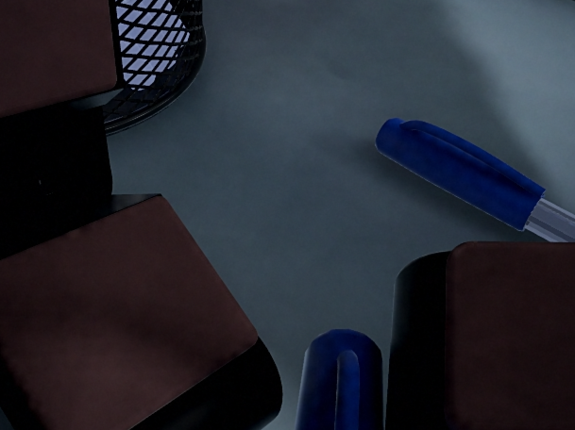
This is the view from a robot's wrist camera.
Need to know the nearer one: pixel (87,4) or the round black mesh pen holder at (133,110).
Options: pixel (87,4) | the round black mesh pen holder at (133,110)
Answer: pixel (87,4)
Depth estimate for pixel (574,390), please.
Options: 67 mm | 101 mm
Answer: 67 mm
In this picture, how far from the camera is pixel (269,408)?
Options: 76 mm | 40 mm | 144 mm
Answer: 76 mm
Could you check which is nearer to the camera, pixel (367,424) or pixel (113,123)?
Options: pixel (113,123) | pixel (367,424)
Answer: pixel (367,424)
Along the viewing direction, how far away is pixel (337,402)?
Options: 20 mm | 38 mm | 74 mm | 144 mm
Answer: 74 mm
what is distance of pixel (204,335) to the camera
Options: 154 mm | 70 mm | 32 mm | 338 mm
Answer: 70 mm
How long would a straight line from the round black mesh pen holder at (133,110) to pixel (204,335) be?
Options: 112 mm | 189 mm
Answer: 112 mm
